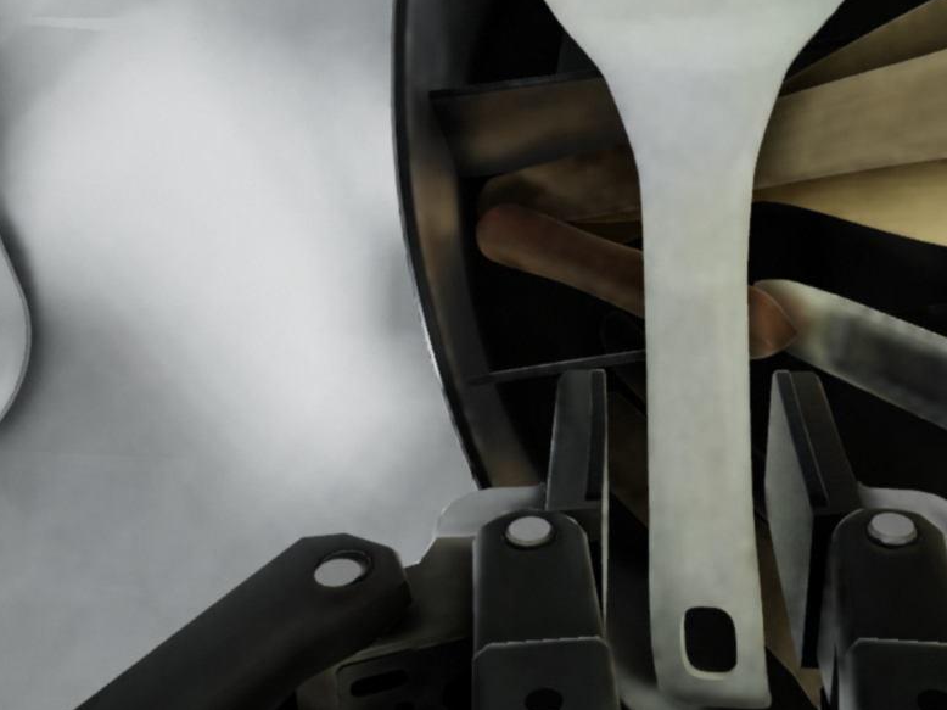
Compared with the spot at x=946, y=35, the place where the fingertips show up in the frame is lower.
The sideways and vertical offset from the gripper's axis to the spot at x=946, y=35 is 4.7cm right and 4.4cm up.
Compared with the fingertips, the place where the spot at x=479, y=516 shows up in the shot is lower.
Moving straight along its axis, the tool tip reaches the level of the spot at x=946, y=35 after 5.9cm.
